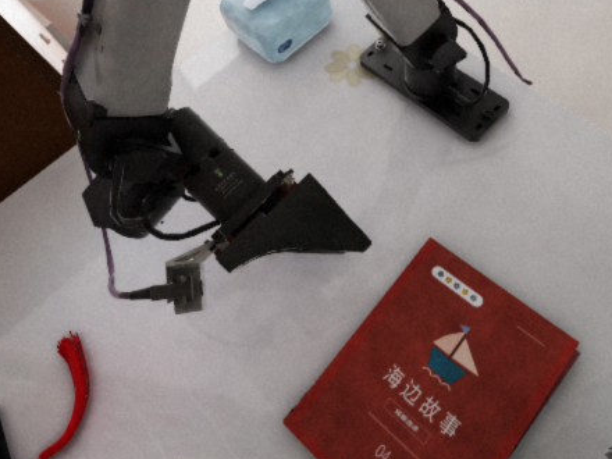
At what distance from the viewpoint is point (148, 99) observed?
358mm

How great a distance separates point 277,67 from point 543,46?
115.0cm

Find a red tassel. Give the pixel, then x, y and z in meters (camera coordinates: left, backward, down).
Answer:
(79, 383), at (0.228, -0.554, 0.152)

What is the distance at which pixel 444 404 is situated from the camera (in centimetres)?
44.7

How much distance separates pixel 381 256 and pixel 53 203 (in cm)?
42.7

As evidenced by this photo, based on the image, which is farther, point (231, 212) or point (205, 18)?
point (205, 18)

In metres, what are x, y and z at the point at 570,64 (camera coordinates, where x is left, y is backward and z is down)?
(-0.814, -1.382, -0.505)

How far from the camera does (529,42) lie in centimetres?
144.2

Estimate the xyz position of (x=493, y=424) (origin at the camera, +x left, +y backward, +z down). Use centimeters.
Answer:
(-16.1, -43.2, 16.4)

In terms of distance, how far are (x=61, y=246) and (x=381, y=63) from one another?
45.9 cm

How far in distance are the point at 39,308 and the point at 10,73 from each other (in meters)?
0.271

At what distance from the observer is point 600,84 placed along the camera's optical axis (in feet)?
4.390

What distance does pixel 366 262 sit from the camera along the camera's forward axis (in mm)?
539

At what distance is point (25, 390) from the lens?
0.575 metres

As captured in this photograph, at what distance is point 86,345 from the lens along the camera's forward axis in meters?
0.578

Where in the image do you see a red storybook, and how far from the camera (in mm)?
[441, 355], 461 mm

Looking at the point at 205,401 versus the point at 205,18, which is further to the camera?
the point at 205,18

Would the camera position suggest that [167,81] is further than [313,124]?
No

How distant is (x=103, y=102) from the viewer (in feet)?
1.130
